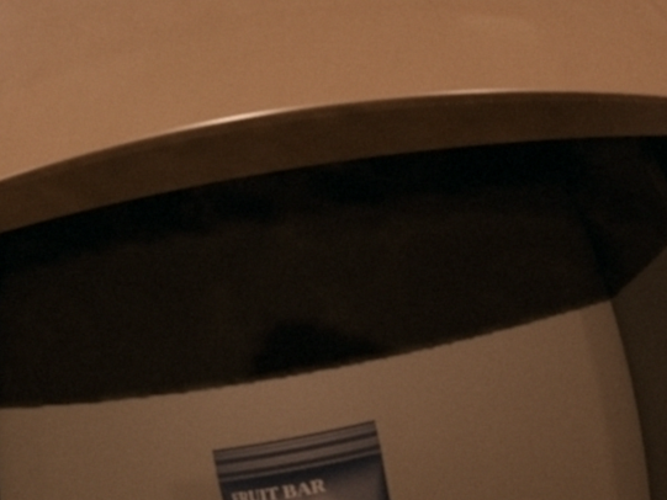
true distance the spot at (599, 291) to the spot at (173, 171): 0.321 m
the spot at (98, 431) / the spot at (568, 358) distance: 0.336 m
depth diff the spot at (98, 431) - the spot at (173, 171): 0.136 m
